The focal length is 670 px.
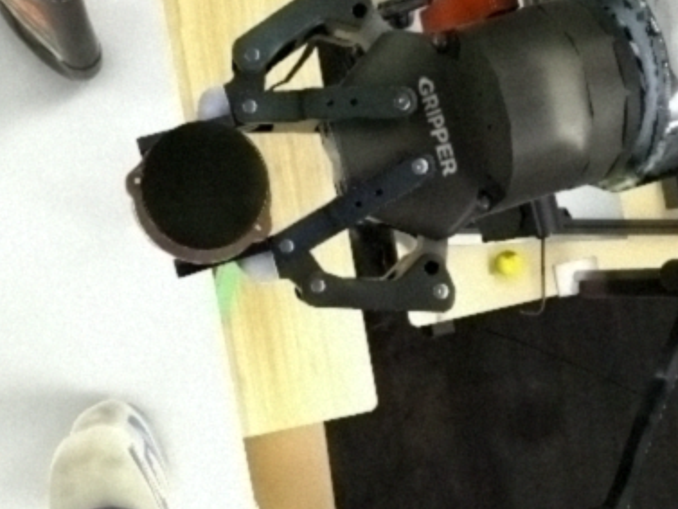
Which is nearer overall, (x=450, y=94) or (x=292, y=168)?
(x=450, y=94)

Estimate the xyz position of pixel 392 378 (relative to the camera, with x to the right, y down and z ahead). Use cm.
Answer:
(14.3, 35.5, 192.9)

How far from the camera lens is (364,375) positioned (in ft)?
2.765

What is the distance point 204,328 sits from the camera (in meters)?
0.389

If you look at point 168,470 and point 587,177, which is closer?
point 587,177

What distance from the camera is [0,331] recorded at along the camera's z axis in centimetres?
35.9

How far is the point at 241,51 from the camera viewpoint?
249 millimetres

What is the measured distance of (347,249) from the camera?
84.6cm

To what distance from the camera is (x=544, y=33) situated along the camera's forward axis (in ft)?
0.823

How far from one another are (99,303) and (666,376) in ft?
2.516

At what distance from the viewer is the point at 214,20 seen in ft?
2.680

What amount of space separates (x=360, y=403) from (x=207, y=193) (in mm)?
674

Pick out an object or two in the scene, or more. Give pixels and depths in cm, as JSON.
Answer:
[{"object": "white sauce bottle", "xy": [112, 468], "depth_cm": 25.2}]

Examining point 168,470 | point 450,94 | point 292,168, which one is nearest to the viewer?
point 450,94

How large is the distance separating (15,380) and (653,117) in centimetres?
33.5

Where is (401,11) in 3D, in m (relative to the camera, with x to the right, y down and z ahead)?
(0.094, -0.387, 1.098)

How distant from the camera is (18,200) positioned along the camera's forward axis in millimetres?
365

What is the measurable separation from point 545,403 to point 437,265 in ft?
6.292
